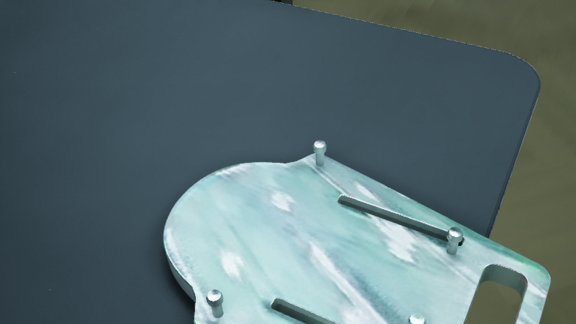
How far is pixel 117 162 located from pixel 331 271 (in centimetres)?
23.7

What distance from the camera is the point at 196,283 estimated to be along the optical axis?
449 mm

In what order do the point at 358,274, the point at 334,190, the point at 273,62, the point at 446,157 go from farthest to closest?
the point at 273,62 > the point at 446,157 > the point at 334,190 > the point at 358,274

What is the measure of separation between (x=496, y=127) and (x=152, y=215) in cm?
32.1

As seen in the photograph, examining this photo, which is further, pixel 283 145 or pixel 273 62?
pixel 273 62

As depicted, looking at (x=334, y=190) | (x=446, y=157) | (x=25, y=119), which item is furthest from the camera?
(x=25, y=119)

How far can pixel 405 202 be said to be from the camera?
49.5cm

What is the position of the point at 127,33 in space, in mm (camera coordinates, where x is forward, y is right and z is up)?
(729, -185, 149)

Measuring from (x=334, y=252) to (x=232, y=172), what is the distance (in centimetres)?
11.8

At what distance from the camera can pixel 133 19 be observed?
2.465 feet

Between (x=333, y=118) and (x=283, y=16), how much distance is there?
19.5 cm

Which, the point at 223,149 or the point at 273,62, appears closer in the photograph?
the point at 223,149

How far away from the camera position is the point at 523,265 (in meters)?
0.448

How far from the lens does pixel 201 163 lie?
1.863ft

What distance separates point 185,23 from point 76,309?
38.8 cm

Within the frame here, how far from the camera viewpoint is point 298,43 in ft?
2.293

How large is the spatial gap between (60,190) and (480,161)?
0.369 meters

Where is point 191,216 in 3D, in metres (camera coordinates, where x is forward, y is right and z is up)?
(0.495, -0.076, -0.043)

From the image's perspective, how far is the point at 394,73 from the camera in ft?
2.137

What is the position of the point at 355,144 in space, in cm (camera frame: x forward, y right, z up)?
(57.6, 6.1, 1.6)

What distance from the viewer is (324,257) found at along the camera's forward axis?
46.0cm

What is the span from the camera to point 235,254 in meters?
0.466

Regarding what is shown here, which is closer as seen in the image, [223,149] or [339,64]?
[223,149]
